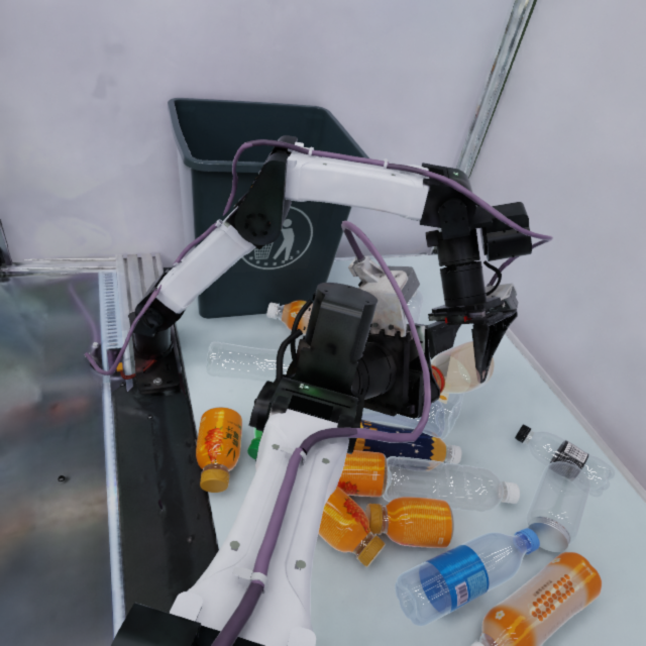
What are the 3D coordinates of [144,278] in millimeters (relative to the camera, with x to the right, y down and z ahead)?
(-380, -96, 1075)

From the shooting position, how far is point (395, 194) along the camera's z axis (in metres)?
0.64

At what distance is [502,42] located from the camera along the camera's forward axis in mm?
1052

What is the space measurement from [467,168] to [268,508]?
1.13m

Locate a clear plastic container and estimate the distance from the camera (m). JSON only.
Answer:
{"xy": [566, 500], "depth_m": 0.750}

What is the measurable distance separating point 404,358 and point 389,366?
1.8 cm

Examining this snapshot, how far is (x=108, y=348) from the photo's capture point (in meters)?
0.91

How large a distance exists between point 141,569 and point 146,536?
0.142 ft

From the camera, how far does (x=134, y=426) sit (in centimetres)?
79.9

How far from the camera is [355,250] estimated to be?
0.52 metres

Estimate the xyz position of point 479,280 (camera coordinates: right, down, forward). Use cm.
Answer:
(21.4, -5.8, 68.7)

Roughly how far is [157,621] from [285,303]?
2.808ft

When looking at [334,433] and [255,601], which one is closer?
[255,601]

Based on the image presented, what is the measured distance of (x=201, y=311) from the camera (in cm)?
100.0

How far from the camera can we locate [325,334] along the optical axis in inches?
16.86

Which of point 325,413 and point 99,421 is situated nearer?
point 325,413

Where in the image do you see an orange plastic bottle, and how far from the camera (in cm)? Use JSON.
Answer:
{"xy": [553, 606], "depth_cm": 63.6}

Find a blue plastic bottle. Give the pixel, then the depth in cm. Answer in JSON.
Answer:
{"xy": [455, 575], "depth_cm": 64.3}

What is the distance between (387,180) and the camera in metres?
0.63
